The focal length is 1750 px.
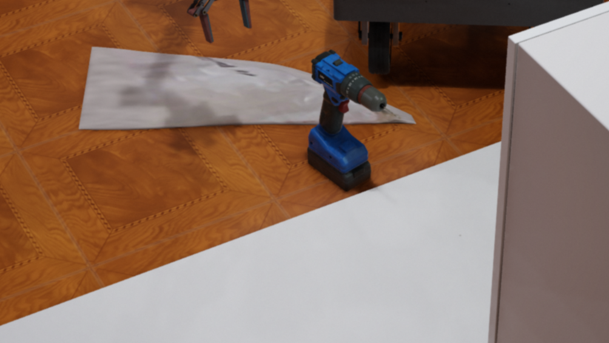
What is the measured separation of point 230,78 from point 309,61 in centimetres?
18.8

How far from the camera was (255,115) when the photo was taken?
12.249ft

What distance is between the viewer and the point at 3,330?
325.7cm

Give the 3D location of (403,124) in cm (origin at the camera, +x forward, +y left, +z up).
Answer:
(372.0, -20.9, 10.0)

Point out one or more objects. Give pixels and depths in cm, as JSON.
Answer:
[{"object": "grey sheet", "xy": [149, 99], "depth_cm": 378.1}, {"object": "blue power drill", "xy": [346, 166], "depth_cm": 352.1}]

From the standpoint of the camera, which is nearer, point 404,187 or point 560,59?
point 560,59

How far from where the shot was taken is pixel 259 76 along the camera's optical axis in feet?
12.57

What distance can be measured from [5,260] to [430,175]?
86.8cm

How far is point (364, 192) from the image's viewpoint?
11.573 feet

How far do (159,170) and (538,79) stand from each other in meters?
1.51

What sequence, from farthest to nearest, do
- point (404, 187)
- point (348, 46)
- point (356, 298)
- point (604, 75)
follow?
point (348, 46), point (404, 187), point (356, 298), point (604, 75)

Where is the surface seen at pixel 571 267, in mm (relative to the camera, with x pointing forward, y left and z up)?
(2331, -356, -128)

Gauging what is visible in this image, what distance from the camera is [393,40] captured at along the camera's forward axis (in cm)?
378.1

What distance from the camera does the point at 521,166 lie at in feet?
7.76

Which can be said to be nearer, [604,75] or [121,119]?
[604,75]

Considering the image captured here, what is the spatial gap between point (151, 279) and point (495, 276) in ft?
3.24

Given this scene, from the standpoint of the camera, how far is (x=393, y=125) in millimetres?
3716

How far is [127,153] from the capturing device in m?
3.67
